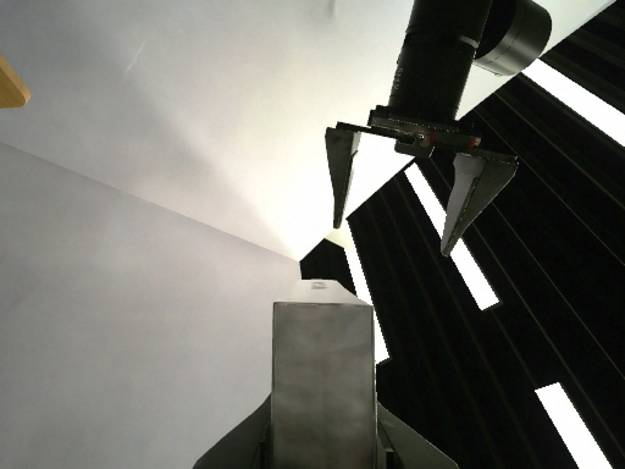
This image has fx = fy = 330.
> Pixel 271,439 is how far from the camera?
13.4 cm
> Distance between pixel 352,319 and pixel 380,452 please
5.5 cm
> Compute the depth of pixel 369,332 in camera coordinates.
13.8 cm
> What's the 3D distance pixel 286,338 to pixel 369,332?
3.5 cm
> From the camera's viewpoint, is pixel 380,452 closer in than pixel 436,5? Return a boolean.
True
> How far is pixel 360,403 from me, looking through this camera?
13.5 cm
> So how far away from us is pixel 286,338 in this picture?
13.8 cm
